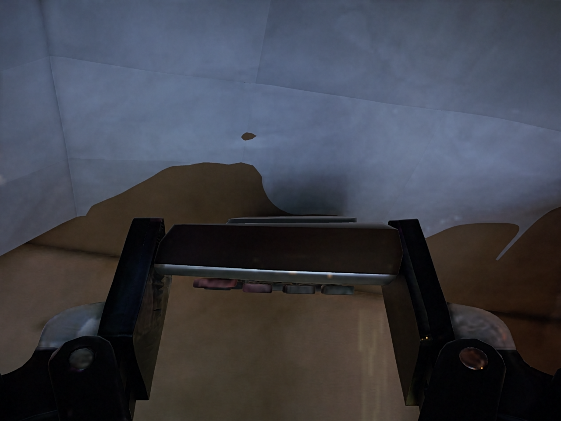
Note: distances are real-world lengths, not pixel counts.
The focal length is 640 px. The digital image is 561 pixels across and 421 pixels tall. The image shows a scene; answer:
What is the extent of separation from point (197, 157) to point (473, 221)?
0.131 metres

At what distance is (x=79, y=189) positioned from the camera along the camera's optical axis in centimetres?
28.3

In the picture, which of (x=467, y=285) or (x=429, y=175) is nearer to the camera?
(x=429, y=175)

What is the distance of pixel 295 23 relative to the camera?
0.195 metres

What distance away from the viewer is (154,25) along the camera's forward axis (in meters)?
0.199

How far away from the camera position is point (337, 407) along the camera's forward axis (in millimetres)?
326

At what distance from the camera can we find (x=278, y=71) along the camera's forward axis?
21.7cm

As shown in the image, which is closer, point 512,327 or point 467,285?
point 467,285

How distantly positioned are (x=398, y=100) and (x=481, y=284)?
0.543ft

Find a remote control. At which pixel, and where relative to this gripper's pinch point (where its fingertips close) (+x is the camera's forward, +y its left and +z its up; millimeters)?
[322, 246], offset (-31, -9, 0)

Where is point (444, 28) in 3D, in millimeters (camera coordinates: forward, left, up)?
(195, -50, 55)

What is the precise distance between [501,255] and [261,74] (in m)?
0.173

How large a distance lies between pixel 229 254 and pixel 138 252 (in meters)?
0.023

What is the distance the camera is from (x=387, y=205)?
28.4 centimetres

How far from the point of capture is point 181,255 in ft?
0.424

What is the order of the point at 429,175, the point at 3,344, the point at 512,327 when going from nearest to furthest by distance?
1. the point at 429,175
2. the point at 3,344
3. the point at 512,327

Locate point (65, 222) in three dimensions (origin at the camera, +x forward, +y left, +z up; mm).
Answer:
(314, 106, -6)

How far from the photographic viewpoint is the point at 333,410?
0.325 meters
